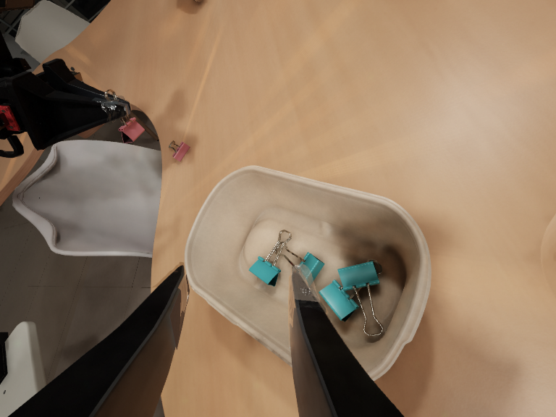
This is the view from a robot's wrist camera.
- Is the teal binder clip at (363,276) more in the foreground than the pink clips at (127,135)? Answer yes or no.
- Yes.
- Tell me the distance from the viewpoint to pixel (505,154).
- 19.5 centimeters.
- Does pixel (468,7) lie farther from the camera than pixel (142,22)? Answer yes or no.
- No.
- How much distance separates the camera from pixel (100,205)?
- 55.3 centimeters.
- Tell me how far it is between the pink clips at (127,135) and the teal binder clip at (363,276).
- 25.1 centimeters.
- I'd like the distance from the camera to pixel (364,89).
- 27.7 centimeters.
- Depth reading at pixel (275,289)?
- 24.9 centimeters.
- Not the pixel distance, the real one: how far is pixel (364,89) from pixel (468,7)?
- 10.5 centimeters.
